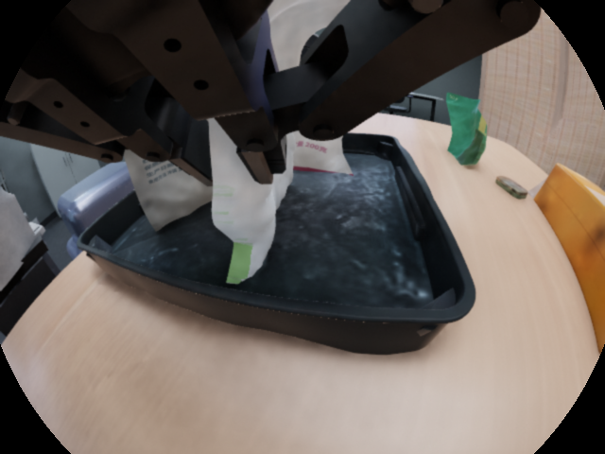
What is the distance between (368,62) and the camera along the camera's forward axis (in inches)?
1.11

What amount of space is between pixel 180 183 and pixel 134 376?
0.143m

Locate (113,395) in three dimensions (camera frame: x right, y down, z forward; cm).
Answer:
(-10.1, 9.1, 6.4)

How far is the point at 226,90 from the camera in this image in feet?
0.095

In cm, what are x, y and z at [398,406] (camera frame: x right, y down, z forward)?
(4.2, 7.8, 6.9)

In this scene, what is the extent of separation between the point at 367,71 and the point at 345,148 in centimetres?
28.4

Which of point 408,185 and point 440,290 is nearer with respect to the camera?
point 440,290

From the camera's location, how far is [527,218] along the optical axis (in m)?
0.168

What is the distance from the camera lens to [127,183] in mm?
336

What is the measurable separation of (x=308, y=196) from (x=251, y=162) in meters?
0.137

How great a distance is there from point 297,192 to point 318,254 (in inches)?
3.53

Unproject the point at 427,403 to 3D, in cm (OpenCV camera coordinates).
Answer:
(5.6, 7.9, 6.7)

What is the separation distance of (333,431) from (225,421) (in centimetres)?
4.6

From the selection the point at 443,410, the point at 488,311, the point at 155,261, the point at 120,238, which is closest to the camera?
the point at 443,410

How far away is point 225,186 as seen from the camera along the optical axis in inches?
3.43

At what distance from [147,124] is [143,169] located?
0.353 ft

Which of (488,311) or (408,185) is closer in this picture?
(488,311)

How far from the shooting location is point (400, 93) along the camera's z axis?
1.37 inches

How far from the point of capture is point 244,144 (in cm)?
5.8

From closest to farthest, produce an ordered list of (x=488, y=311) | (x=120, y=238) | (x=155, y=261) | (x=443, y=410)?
(x=443, y=410), (x=488, y=311), (x=155, y=261), (x=120, y=238)

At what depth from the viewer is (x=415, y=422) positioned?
6.1 cm

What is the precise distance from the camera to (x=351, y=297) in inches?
4.49

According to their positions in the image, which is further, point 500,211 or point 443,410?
point 500,211
